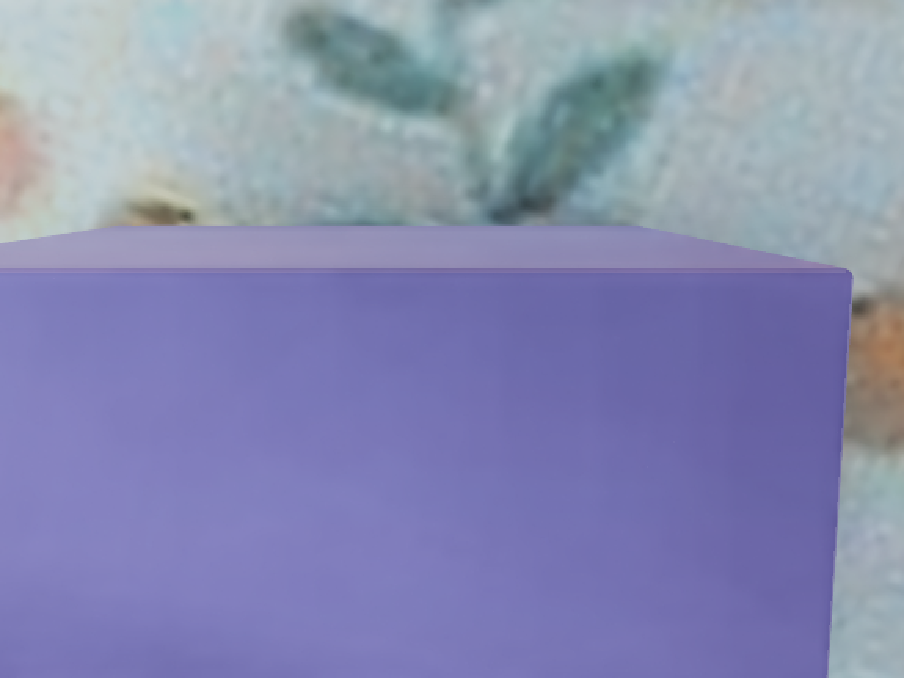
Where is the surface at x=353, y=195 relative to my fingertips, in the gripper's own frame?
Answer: 0.8 cm to the left, 3.8 cm up, 5.1 cm forward
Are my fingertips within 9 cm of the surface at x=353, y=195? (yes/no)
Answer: Yes
